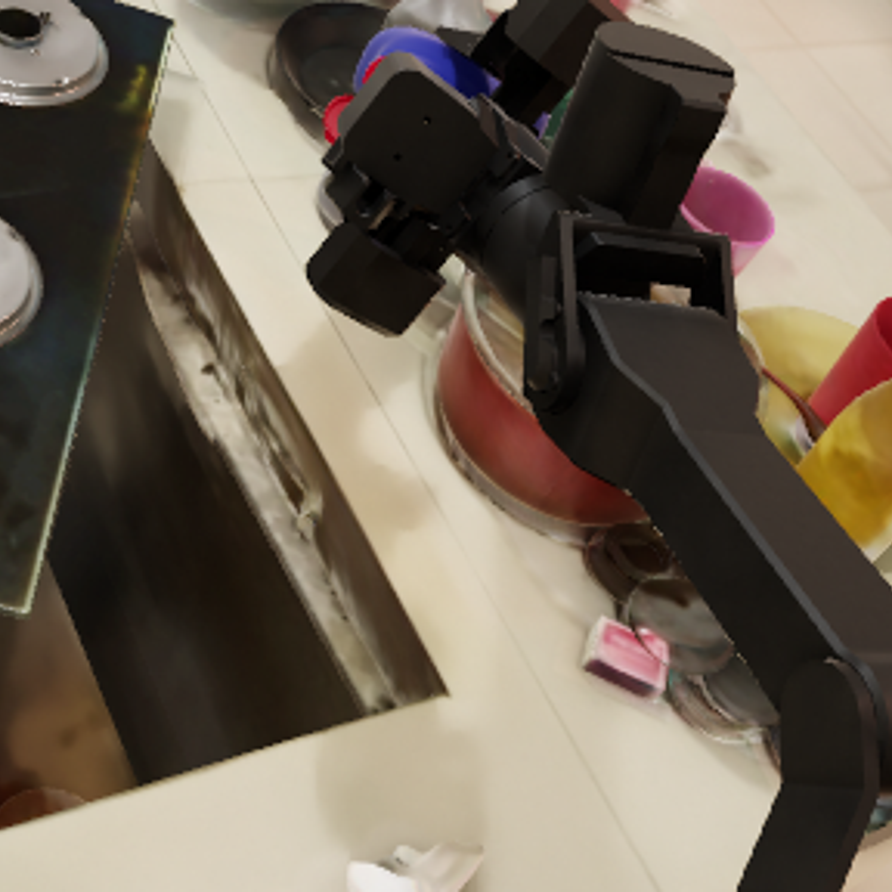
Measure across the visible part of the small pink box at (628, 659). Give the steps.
Physical size: about 5.4 cm
Edge pixels: (588, 639), (665, 678)
Apparent size = sqrt((665 - 588)^2 + (678 - 639)^2) = 86 px
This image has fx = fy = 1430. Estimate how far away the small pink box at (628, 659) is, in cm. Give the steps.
Depth = focal length * physical size / apparent size = 1430 * 5.4 / 86 = 89.8 cm
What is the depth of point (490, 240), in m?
0.606
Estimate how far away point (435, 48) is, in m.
0.704
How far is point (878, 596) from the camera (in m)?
0.426
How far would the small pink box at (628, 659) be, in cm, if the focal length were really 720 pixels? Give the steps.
Depth = focal length * physical size / apparent size = 720 * 5.4 / 86 = 45.2 cm
